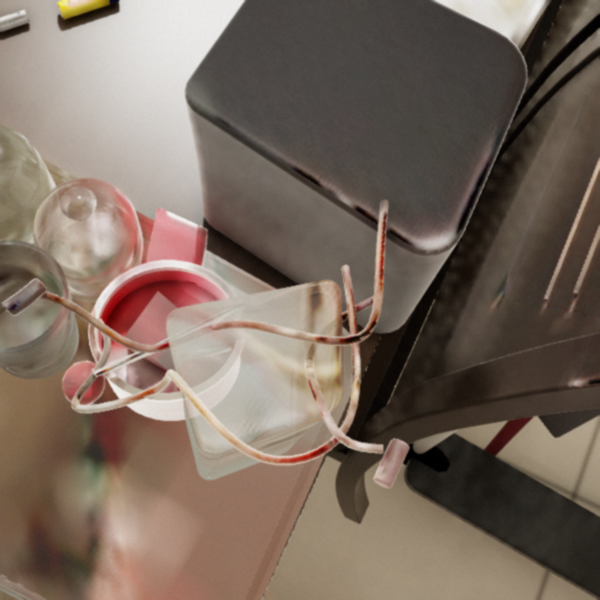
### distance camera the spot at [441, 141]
About 51.3cm.

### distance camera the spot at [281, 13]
About 52.8cm.

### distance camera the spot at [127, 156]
About 71.2cm.

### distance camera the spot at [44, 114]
About 71.6cm.

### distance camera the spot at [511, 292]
About 72.6cm.

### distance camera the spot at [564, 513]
About 139.1cm.

